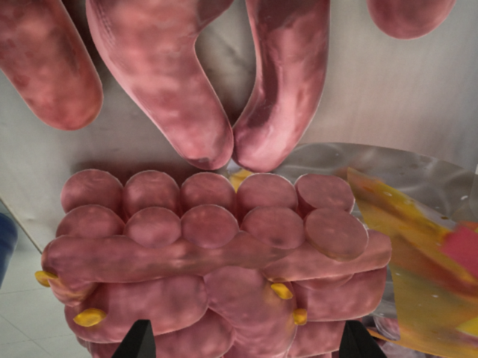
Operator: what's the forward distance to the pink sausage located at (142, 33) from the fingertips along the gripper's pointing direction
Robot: Around 11.2cm to go.
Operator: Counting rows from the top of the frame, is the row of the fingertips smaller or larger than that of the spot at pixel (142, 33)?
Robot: The row number is larger for the fingertips.
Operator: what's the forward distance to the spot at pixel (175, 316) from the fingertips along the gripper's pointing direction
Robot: Around 8.4cm to go.
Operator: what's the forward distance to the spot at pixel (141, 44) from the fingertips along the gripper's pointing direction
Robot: Around 11.3cm to go.
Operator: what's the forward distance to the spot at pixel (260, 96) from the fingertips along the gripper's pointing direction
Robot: Around 14.3cm to go.
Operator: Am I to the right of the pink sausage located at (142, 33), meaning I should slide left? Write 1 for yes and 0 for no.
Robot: 1
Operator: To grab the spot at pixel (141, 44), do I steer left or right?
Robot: My answer: left.
